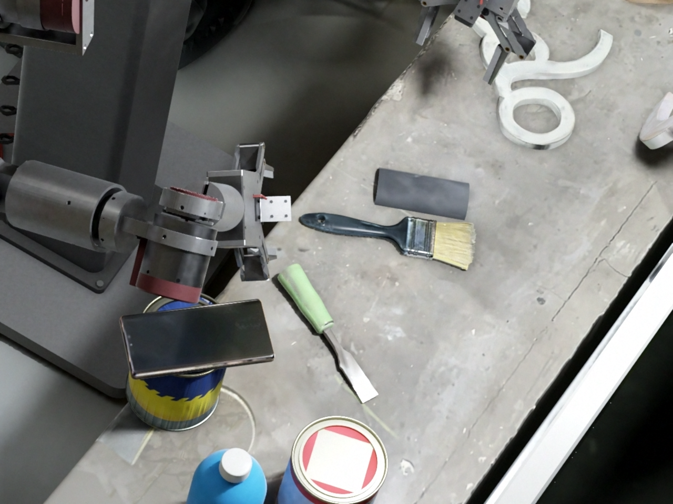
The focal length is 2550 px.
Input: Could you estimate how far the black phone at pixel (246, 331) is from the camera?
a. 2.85 m
b. 5.61 m
c. 2.03 m
d. 4.00 m
Output: a.
Input: Could you estimate how far the dark grey curved sheet at pixel (421, 187) is from the camera?
a. 6.31 m
b. 3.14 m
c. 1.57 m
Output: b.
Input: Could you estimate how far the dark blue handled paintbrush at pixel (412, 241) is from the camera?
a. 1.81 m
b. 5.33 m
c. 3.11 m
d. 9.13 m
Output: c.
Input: Could you estimate how far the green handled chisel at pixel (358, 380) is from the camera?
a. 1.85 m
b. 1.13 m
c. 3.00 m
Output: c.
Input: Could you estimate how far the point at (415, 15) is from the camera?
a. 6.61 m
b. 3.97 m
Output: b.
